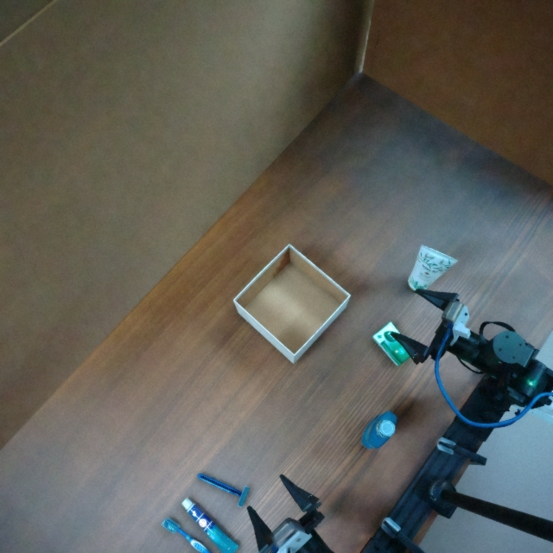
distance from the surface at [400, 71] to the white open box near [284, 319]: 73.0 cm
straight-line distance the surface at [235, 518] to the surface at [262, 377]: 29.8 cm
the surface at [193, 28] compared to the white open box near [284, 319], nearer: the surface at [193, 28]
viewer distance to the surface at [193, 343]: 117.5 cm
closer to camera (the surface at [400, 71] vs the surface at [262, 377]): the surface at [262, 377]
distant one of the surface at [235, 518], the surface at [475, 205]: the surface at [475, 205]
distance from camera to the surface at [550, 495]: 170.5 cm
